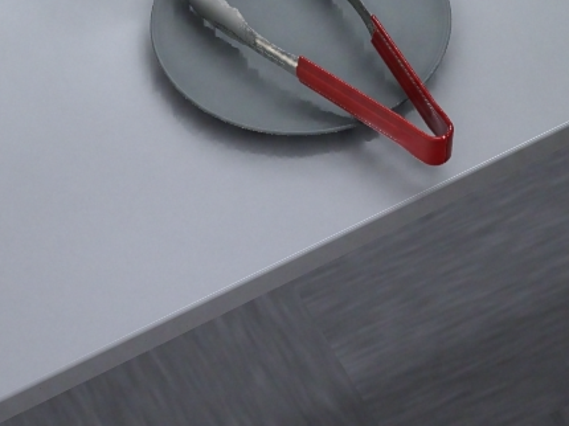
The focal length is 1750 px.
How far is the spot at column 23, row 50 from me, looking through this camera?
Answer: 1.197 m.
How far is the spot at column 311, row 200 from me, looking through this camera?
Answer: 1.113 m.
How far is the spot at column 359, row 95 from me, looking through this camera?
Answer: 1.108 m.
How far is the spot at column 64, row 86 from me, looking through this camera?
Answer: 1.177 m.
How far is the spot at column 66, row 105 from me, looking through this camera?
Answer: 1.167 m.
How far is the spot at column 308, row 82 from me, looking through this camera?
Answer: 1.133 m.
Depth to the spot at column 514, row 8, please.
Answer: 1.204 m.
